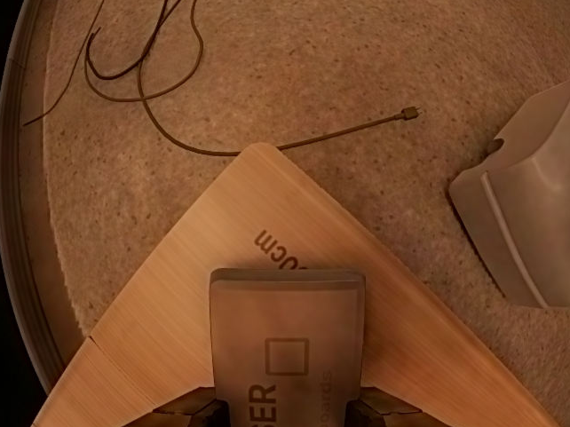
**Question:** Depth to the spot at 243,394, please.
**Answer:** It's roughly 0.077 m from the lens.

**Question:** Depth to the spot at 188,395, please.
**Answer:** It's roughly 0.076 m from the lens.

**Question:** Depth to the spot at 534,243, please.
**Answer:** It's roughly 0.358 m from the lens.

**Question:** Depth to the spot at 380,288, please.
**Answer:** It's roughly 0.127 m from the lens.

